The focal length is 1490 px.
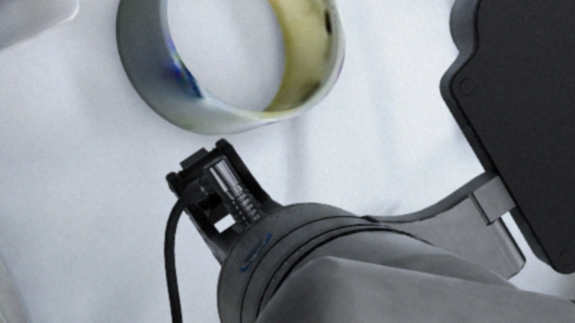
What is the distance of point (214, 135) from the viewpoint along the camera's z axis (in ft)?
2.333

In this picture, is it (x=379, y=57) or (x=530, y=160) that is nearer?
(x=530, y=160)

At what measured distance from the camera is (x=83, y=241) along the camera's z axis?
67.4cm

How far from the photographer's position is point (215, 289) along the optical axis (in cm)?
70.2

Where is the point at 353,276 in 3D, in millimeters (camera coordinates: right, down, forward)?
(11, 20, 259)

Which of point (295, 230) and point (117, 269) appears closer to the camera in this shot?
point (295, 230)

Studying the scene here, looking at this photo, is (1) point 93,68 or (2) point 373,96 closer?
(1) point 93,68

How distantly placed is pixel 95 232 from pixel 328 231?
0.305 meters

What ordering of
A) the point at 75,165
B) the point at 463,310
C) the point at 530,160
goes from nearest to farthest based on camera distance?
the point at 463,310, the point at 530,160, the point at 75,165

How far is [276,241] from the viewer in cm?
41.0

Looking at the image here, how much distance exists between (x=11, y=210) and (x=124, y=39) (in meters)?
0.097

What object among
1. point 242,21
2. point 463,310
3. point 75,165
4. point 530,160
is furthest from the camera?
point 242,21

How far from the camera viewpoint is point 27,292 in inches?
25.92

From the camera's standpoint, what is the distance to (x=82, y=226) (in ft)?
2.214

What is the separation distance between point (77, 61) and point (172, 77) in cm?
4.6

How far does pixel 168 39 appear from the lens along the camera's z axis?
66.9 centimetres

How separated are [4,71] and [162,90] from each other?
7.2cm

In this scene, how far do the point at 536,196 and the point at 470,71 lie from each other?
0.039 m

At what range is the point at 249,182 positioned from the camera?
0.526m

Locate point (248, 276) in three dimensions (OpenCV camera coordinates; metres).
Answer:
(-0.011, 0.032, 0.411)

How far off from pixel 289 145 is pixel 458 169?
0.334 feet

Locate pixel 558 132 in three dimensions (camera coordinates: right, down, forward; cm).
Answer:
(7.4, -0.8, 40.5)

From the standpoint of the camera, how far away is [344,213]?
1.406 ft
